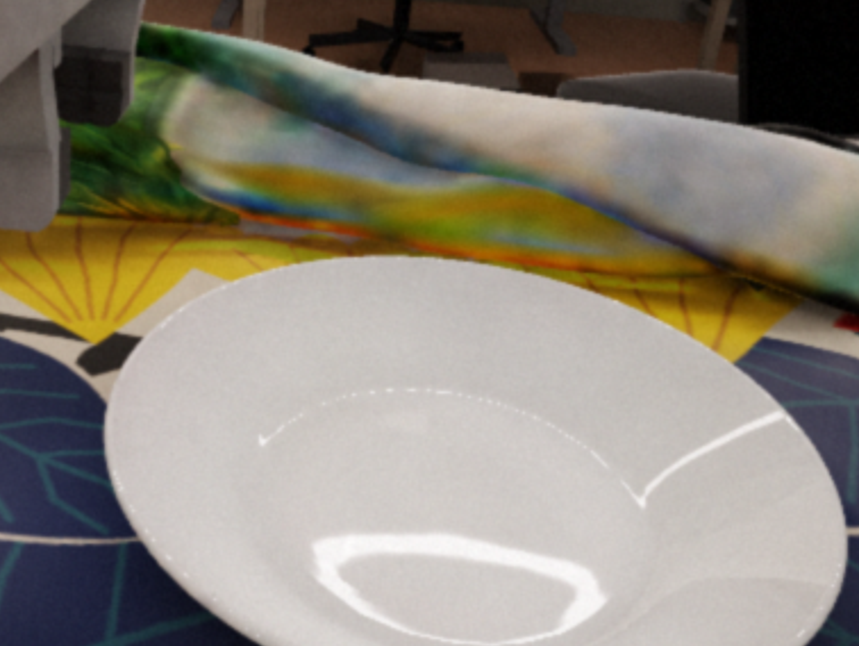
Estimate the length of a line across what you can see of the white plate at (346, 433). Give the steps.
Physical size ≈ 19.8 cm
Edge pixels: (109, 473), (828, 473)
Apparent size = 828 − 109 = 719 px
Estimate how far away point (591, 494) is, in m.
0.31
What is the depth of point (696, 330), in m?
0.41
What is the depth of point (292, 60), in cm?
50.2
